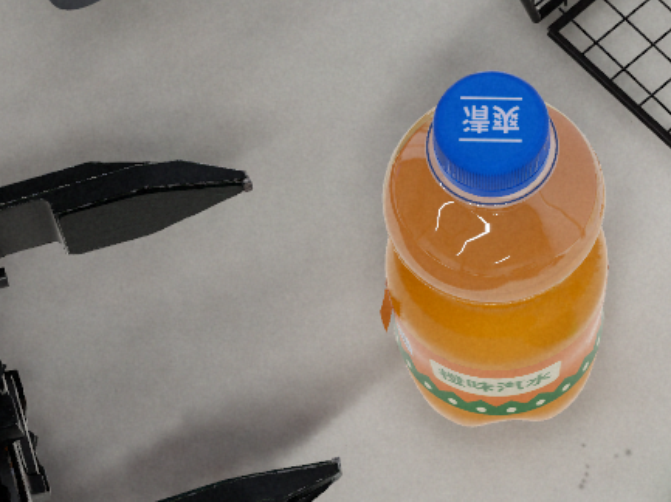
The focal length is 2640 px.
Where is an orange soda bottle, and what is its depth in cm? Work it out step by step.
Pixel: (484, 329)
Edges: (386, 267), (607, 261)
Apparent size = sqrt((607 - 386)^2 + (267 - 261)^2) = 221 px
Physical size ≈ 5.9 cm
Depth = focal length * physical size / apparent size = 2640 * 5.9 / 221 = 70.5 cm
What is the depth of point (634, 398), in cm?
77.4
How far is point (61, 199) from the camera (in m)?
0.70
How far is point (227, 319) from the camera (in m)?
0.79
